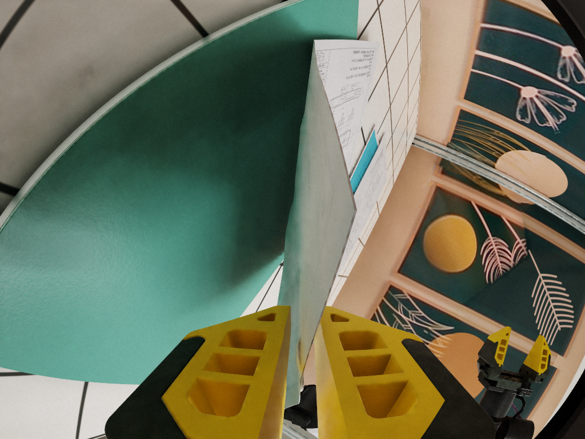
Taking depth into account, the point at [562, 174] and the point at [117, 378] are 94.7 cm apart.
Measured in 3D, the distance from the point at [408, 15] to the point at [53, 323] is 51.9 cm.
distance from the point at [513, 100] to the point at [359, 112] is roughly 46.2 cm
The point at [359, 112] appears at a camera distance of 27.1 cm.
